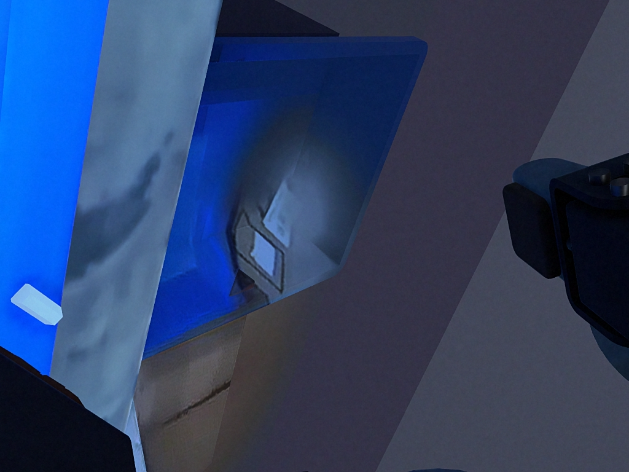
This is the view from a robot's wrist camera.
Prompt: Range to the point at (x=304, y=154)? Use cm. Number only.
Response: 97.0

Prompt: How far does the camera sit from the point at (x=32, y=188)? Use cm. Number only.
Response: 10.0

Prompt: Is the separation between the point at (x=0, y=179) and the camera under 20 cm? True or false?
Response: true

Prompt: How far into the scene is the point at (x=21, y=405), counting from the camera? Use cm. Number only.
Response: 7.1

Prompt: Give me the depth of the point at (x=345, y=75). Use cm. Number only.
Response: 91.0

